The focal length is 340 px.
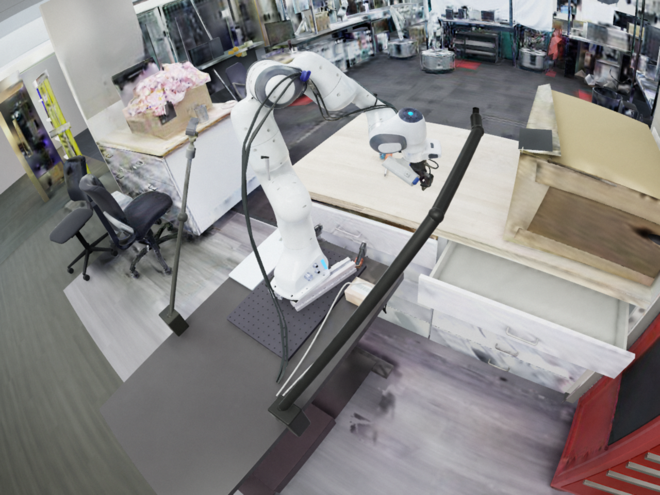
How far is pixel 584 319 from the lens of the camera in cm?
93.1

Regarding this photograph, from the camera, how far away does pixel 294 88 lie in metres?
0.715

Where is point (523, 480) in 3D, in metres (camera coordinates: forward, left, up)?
(1.126, -0.874, -1.053)

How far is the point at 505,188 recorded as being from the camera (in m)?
1.256

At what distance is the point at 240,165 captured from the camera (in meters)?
2.789

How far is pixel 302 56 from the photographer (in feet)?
2.462

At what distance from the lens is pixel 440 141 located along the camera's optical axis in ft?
5.244

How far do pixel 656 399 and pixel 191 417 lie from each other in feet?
4.493

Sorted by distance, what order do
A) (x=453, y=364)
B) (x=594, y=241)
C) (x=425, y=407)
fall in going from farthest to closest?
(x=453, y=364) → (x=425, y=407) → (x=594, y=241)

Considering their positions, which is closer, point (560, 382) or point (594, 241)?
point (594, 241)

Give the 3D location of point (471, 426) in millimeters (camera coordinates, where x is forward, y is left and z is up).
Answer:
(1384, -672, -851)

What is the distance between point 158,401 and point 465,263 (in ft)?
3.942

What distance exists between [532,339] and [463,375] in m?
0.757

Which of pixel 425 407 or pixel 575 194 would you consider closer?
pixel 575 194

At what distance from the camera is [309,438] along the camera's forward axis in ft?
4.281

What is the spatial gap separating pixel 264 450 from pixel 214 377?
1.011 feet

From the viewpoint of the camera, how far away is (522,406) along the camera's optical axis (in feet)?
4.549

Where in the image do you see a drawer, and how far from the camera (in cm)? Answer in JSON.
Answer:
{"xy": [523, 369], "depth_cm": 134.9}
